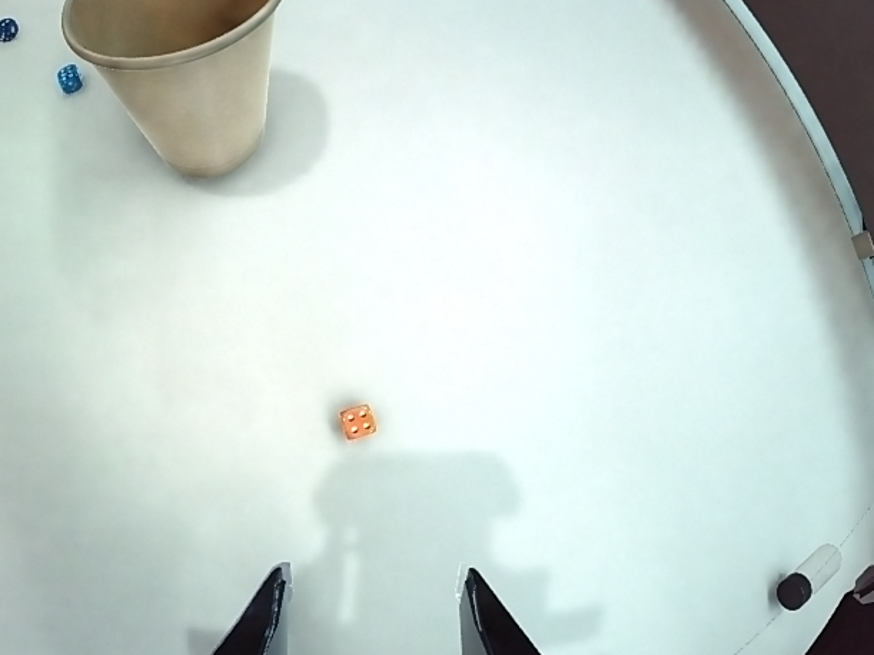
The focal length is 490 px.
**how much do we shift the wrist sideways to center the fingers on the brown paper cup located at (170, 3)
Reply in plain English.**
Approximately 0.084 m to the left.

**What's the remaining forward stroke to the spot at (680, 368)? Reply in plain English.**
About 0.118 m.

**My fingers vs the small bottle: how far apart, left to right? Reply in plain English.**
Approximately 0.293 m to the right.

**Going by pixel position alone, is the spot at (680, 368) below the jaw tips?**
No.

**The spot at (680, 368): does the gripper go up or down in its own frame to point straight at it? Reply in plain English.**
Move the gripper down.

